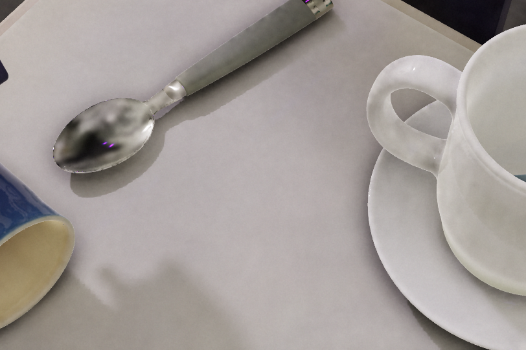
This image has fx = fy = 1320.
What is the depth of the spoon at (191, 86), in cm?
67.1
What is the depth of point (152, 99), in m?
0.634
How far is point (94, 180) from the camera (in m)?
0.616
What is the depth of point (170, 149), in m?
0.628
